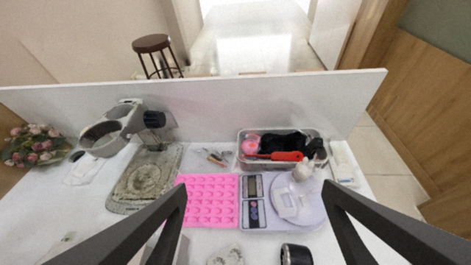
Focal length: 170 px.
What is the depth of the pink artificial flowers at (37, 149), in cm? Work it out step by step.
Real span: about 12.2 cm
Opposite edges: (37, 126), (37, 164)
Apparent span = 164 - 126 = 38 px
Distance from the camera = focal length * real span / apparent span = 170 * 12.2 / 38 = 54.6 cm
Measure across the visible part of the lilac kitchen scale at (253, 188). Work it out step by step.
Real span: about 14.9 cm
Opposite edges: (282, 171), (282, 233)
Apparent span = 233 - 171 = 62 px
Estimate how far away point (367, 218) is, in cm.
7.0
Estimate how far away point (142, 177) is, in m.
0.509
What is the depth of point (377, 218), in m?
0.065
